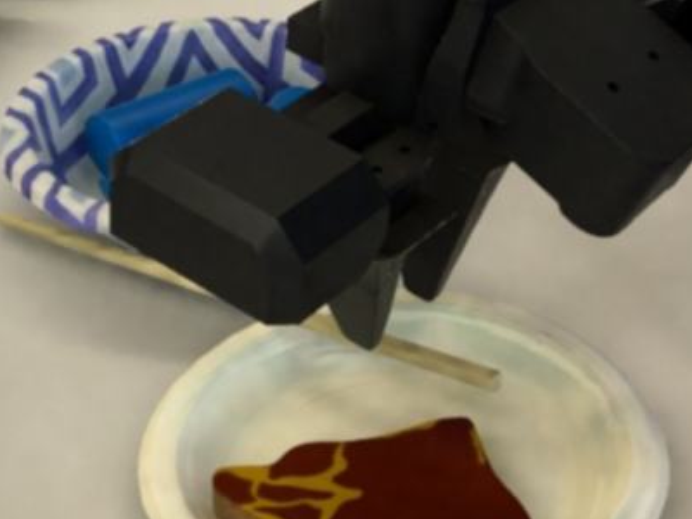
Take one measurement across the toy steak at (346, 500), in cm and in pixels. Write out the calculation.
Physical span ≈ 8.6 cm
Endpoints: (212, 500), (519, 500)
Apparent span = 519 - 212 = 307 px
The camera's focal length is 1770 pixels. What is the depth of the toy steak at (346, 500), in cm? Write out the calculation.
Depth = focal length · physical span / apparent span = 1770 · 8.6 / 307 = 49.6 cm
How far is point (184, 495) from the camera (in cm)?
50.1
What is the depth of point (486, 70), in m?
0.44
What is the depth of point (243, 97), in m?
0.45
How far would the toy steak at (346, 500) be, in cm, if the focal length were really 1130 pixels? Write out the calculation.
Depth = focal length · physical span / apparent span = 1130 · 8.6 / 307 = 31.7 cm
